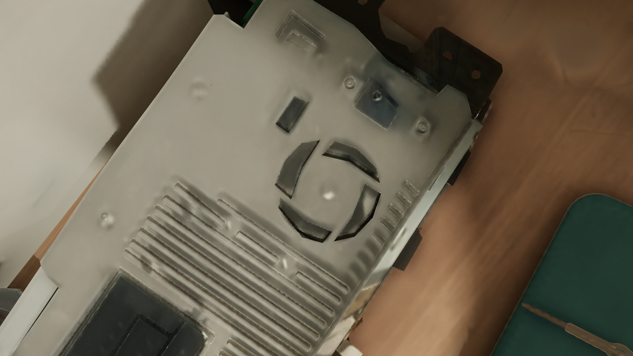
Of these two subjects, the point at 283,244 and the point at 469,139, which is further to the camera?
the point at 469,139

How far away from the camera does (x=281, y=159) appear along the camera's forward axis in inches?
14.41

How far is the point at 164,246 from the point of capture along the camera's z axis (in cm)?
36.4

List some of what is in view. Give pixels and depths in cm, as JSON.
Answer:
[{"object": "clear screwdriver", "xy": [616, 354], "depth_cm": 45.8}]

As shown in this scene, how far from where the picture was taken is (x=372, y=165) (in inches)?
14.48

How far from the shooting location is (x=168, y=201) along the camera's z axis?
364 millimetres

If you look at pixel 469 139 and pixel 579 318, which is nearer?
pixel 579 318

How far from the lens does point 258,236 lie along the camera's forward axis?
1.189 feet

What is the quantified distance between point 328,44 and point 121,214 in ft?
0.341

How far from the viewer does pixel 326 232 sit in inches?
14.33

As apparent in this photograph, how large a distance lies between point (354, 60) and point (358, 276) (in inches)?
3.31

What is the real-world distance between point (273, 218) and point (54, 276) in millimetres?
87

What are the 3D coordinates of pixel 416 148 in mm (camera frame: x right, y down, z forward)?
(39, -11, 366)

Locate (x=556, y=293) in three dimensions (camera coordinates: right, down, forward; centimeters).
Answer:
(12.1, 5.8, 47.9)

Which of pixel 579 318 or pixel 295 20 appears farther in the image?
pixel 579 318

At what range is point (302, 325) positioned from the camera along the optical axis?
356 millimetres

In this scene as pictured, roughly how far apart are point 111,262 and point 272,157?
2.89 inches

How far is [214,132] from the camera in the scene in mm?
369
